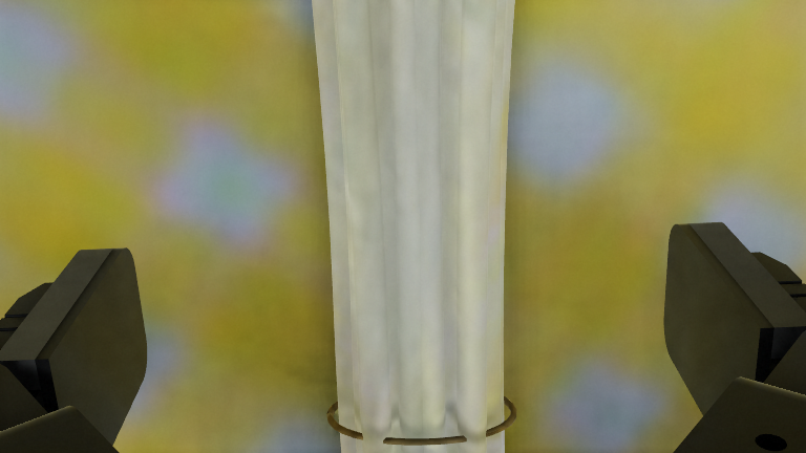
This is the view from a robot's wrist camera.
claw tip to point (393, 232) distance = 1.7 inches
point (564, 93) left or right of hand = right
point (564, 93) forward distance from tips along the tool axis = 2.4 inches
TCP approach offset of point (156, 83) = 2.4 inches
offset from gripper axis to point (156, 83) = 2.0 inches left and 0.7 inches up
